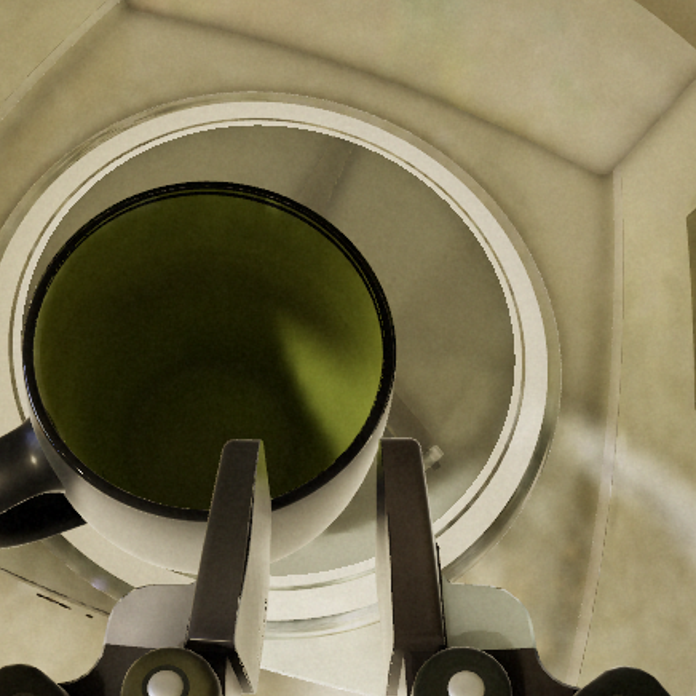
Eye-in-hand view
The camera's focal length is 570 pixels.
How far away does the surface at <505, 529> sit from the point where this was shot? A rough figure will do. 9 inches
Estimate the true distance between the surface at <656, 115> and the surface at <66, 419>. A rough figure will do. 14 inches
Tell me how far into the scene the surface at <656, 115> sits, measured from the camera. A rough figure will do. 12 inches
